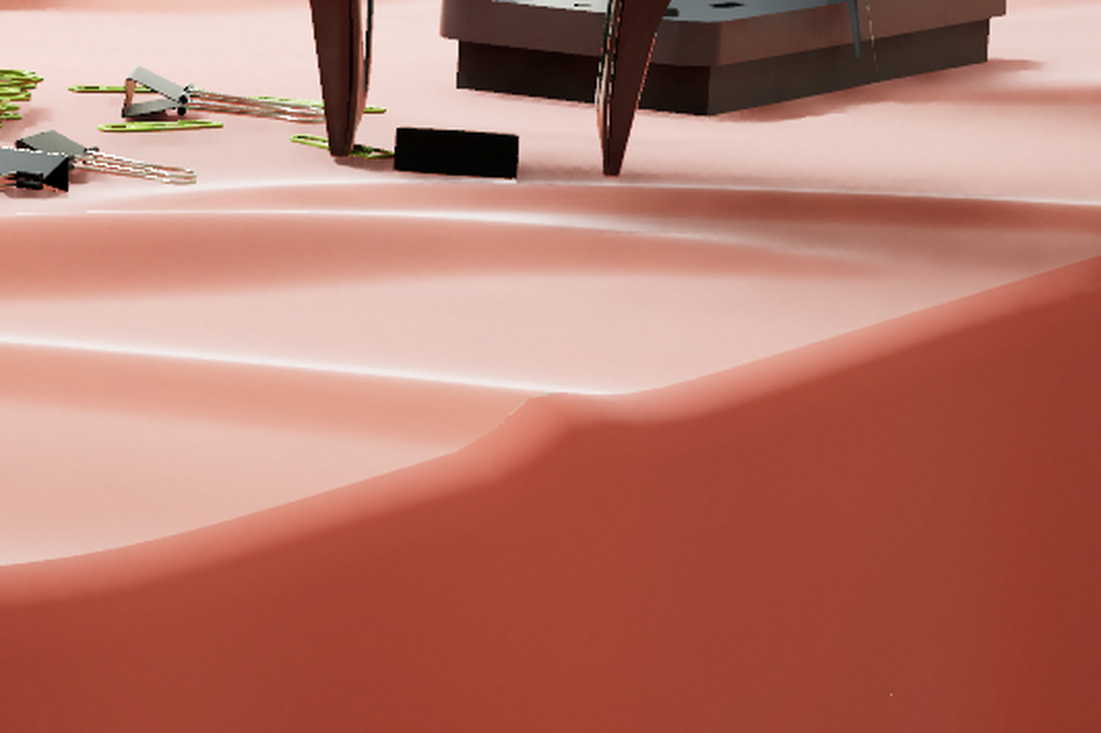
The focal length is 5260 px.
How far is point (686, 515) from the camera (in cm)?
79.7
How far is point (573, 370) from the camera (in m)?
0.821
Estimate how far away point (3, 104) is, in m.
1.090
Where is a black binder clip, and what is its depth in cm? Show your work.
Pixel: (490, 151)
Edges: (394, 149), (518, 156)
Size in the image = √((518 − 394)² + (156 − 149)²) = 124 px
Real size ≈ 2.5 cm
Distance = focal length × real size / size in the image = 5260 × 2.5 / 124 = 106.0 cm
